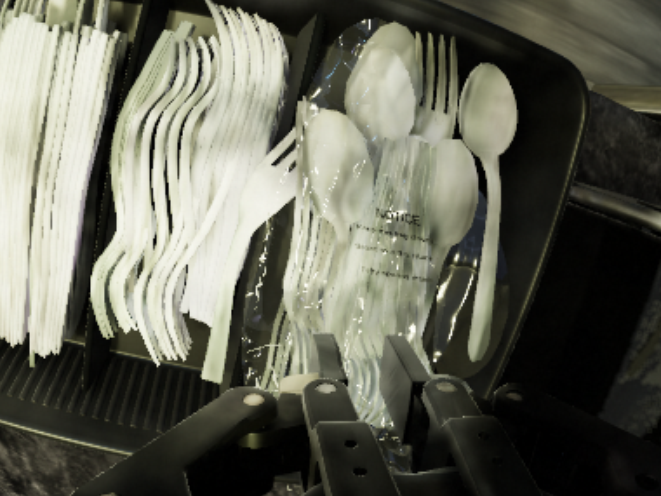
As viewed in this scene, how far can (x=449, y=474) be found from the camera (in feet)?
0.298

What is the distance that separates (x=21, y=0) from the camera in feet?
0.559

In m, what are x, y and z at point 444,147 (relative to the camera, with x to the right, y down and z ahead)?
(0.050, -0.044, 0.208)

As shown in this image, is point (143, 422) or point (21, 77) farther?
point (143, 422)

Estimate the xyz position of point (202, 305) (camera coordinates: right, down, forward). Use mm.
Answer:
(-62, 28, 234)

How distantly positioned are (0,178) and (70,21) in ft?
0.262

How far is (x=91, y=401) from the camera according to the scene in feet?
0.763

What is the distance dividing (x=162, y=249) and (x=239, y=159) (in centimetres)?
5.5

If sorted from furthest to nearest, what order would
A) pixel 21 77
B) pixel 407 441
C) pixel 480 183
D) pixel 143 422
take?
pixel 480 183 > pixel 143 422 > pixel 21 77 > pixel 407 441

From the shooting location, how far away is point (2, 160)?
0.615 ft

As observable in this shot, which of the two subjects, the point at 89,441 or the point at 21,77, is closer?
the point at 21,77

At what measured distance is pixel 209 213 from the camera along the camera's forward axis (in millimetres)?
219

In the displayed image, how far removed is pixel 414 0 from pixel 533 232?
12.4 cm

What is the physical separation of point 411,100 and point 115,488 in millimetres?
175

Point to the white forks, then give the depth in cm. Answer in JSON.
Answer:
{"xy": [244, 70], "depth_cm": 20.3}

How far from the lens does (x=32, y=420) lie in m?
0.205

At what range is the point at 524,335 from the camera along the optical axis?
29.5 centimetres

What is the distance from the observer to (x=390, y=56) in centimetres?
19.1

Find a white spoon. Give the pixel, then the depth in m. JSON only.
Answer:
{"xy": [487, 127], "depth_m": 0.225}
